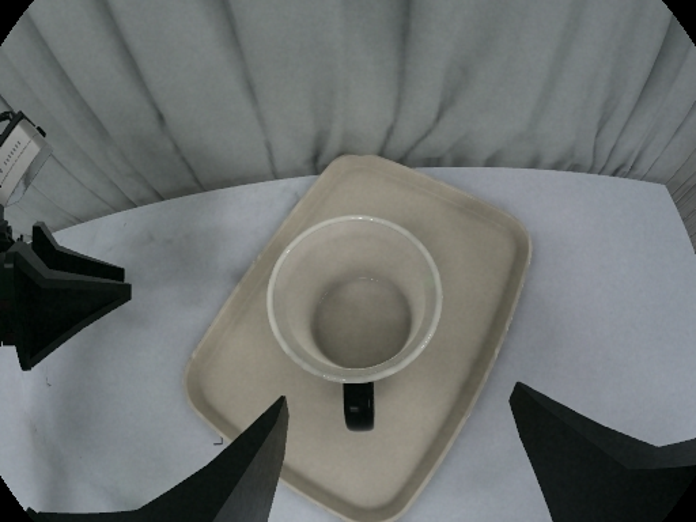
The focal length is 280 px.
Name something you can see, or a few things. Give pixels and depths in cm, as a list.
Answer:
- cream mug (344, 303): 19.0 cm

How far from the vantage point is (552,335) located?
170 millimetres

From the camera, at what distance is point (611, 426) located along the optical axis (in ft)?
0.420

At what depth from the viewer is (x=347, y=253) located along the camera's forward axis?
0.543 feet

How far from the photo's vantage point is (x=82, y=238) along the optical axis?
10.45 inches

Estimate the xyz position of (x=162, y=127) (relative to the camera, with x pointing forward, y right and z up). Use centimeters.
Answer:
(18.7, -16.0, 11.6)

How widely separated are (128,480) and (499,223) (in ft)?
1.327

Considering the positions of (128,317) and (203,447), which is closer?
(203,447)

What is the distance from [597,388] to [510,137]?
22.8 centimetres

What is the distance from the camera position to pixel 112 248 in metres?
0.248

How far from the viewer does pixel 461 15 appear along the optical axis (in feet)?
0.380

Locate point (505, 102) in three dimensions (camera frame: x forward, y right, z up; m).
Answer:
(0.174, 0.124, 0.125)

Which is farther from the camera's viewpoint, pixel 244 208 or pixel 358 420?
pixel 244 208

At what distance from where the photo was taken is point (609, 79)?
0.410ft

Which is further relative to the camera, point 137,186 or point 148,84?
point 137,186

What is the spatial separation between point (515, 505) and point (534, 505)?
0.059 feet

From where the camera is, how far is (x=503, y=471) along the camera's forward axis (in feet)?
0.444

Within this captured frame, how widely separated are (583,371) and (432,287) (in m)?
0.167
